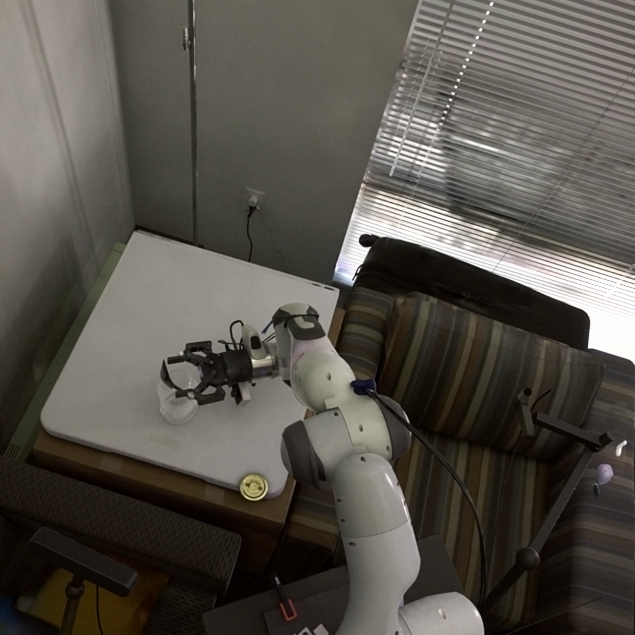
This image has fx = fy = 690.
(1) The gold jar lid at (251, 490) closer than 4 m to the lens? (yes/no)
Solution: Yes
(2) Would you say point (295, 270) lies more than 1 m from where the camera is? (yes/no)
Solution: Yes
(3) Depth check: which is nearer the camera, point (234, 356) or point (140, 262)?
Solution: Point (234, 356)
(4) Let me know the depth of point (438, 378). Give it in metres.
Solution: 1.88 m
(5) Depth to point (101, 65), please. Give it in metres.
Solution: 1.88 m
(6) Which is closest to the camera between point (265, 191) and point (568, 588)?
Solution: Point (568, 588)
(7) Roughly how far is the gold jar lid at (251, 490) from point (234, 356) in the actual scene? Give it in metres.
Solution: 0.32 m
